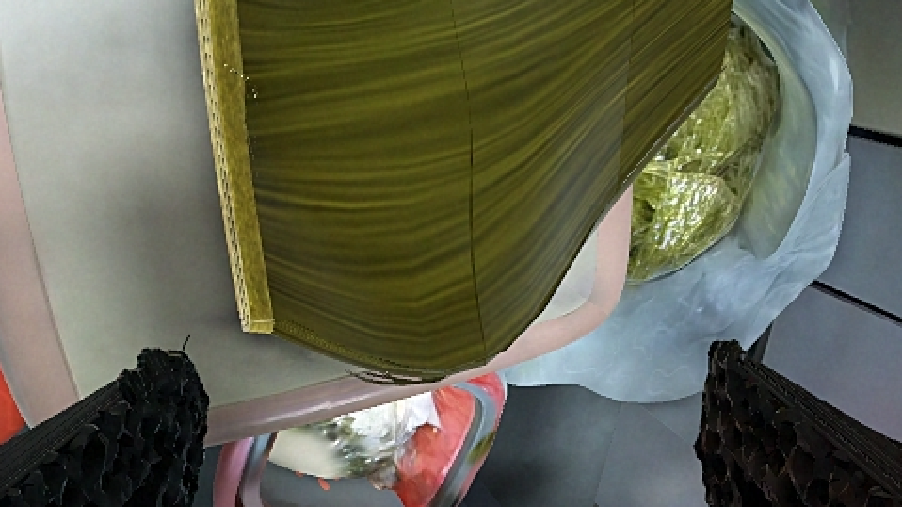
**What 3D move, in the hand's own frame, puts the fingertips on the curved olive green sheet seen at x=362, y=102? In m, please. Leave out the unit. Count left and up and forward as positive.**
0.022, 0.012, 0.086

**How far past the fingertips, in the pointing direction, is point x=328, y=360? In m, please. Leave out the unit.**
0.115

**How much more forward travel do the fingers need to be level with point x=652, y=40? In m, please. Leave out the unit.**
0.131

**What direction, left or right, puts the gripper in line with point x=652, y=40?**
right

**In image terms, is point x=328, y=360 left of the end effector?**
yes

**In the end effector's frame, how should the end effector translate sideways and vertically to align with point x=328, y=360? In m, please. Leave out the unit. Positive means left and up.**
0.045, -0.102

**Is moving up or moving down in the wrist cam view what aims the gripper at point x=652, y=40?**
up

